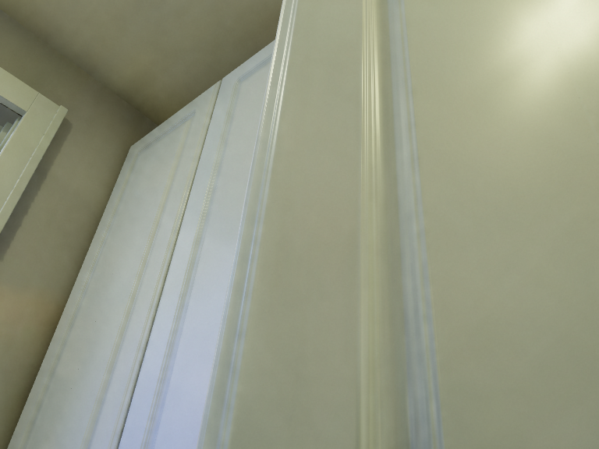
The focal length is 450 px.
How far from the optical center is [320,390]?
0.174 meters

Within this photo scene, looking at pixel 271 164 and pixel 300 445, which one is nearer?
pixel 300 445

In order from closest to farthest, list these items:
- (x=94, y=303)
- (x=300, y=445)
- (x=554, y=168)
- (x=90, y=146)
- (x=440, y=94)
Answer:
(x=300, y=445), (x=554, y=168), (x=440, y=94), (x=94, y=303), (x=90, y=146)

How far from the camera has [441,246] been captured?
210 mm

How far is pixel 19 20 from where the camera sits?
1111mm

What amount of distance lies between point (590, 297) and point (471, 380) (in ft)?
0.222

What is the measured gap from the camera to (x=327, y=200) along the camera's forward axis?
0.226m

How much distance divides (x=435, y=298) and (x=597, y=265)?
0.251ft

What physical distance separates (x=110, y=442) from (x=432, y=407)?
57.7cm

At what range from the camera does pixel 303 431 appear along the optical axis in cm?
16.6

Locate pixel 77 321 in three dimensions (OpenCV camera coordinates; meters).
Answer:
(-0.432, 0.189, 0.878)

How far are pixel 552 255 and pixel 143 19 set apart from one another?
3.680ft

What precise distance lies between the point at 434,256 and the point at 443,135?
80 mm

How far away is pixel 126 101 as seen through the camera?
1.298 m

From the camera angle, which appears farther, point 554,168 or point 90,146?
point 90,146

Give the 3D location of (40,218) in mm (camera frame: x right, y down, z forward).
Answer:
(-577, -13, 1004)

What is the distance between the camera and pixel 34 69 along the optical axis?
1.109 meters

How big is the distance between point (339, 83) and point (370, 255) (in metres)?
0.123

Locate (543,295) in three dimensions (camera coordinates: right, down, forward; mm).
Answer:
(105, 30, 195)

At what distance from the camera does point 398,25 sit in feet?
1.039

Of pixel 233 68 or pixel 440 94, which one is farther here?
pixel 233 68

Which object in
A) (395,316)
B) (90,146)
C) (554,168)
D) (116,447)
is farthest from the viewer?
(90,146)

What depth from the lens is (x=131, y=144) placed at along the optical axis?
1.265m
